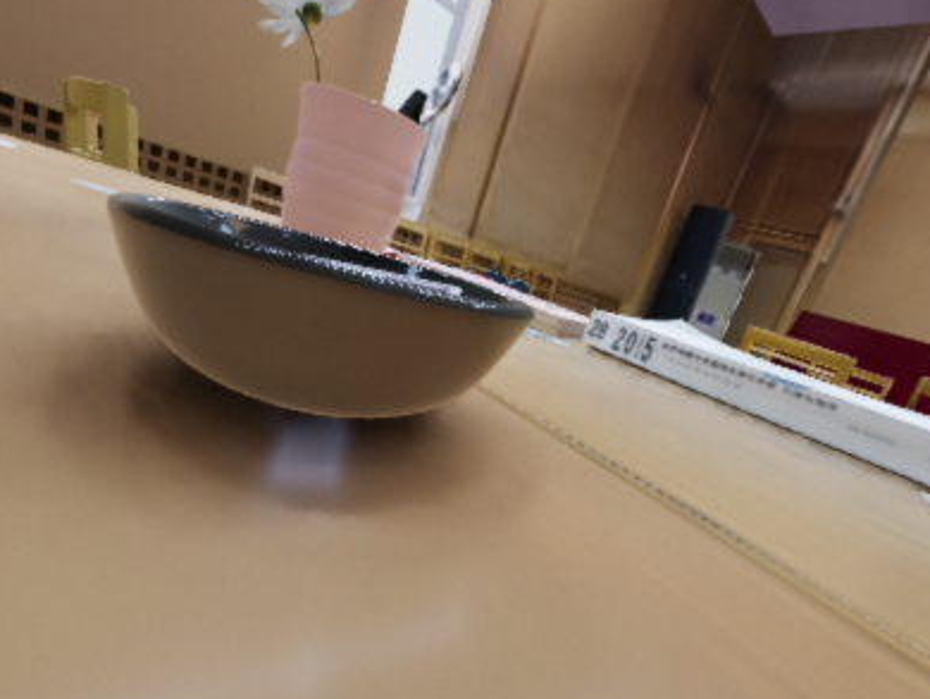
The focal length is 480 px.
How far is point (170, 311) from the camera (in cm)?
7.8
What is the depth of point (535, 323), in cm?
41.8
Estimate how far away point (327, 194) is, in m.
0.275
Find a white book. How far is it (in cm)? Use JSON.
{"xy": [783, 392], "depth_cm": 30.3}
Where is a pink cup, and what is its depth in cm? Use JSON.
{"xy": [332, 153], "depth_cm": 27.0}
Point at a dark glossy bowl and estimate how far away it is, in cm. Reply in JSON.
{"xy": [358, 361], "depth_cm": 7.8}
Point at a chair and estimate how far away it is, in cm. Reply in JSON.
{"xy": [118, 118], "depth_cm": 95.9}
